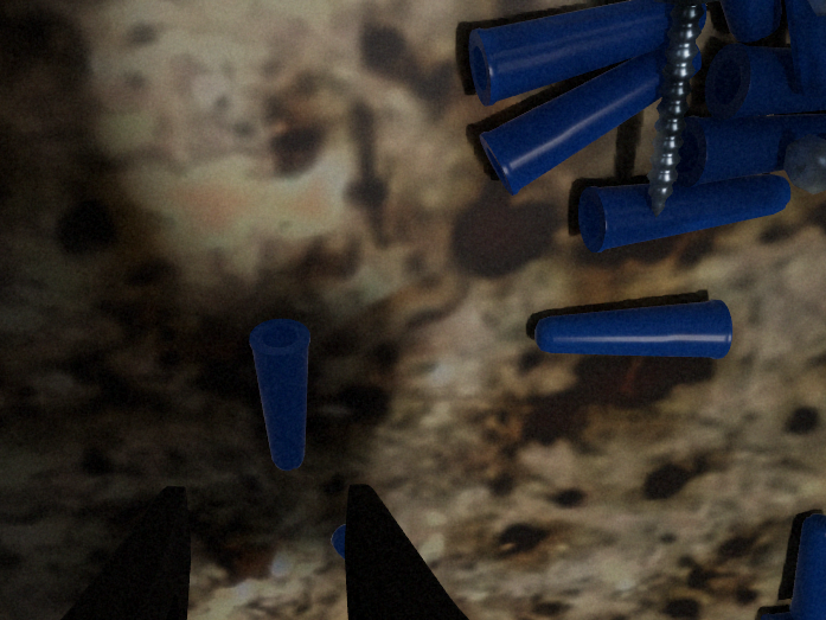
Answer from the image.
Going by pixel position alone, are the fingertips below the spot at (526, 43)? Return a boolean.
true
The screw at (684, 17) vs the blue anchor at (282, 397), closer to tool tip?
the blue anchor
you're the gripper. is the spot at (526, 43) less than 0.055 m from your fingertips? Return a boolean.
false
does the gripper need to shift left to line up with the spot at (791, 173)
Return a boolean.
false
